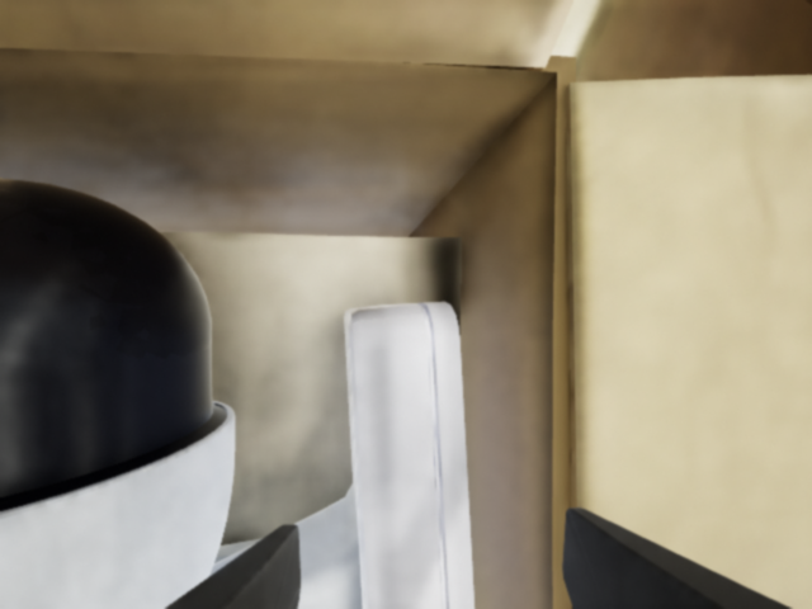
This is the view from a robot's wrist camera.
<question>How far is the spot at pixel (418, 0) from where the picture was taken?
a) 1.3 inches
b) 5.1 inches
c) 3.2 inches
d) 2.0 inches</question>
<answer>c</answer>
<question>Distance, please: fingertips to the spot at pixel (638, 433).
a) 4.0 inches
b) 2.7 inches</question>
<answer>b</answer>
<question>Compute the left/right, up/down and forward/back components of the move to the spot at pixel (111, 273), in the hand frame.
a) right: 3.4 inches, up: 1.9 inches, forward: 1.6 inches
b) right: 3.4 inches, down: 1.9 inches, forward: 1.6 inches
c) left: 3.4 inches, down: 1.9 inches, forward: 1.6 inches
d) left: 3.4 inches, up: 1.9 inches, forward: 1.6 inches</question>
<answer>d</answer>
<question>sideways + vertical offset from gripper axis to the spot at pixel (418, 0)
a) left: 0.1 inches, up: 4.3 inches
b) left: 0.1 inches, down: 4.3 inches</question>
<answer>a</answer>
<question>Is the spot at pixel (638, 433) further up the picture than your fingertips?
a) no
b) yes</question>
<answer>b</answer>
